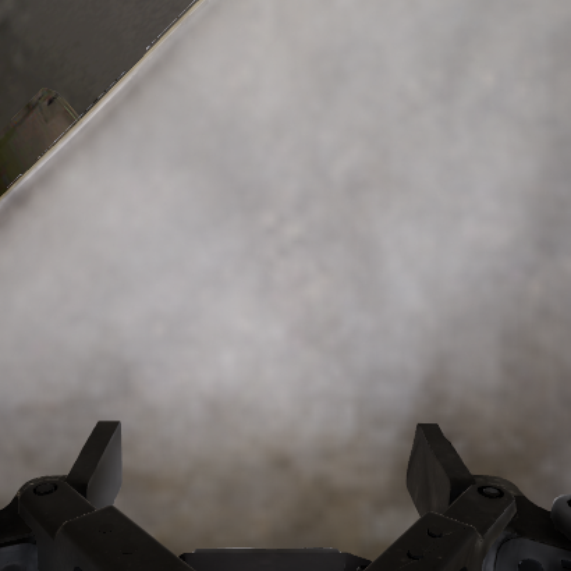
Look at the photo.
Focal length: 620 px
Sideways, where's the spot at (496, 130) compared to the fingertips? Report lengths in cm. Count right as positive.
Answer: 8
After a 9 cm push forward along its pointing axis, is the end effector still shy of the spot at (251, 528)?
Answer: no
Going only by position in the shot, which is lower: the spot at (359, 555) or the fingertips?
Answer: the spot at (359, 555)
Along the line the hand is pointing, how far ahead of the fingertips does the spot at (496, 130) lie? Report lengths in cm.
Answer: 3
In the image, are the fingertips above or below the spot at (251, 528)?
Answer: above
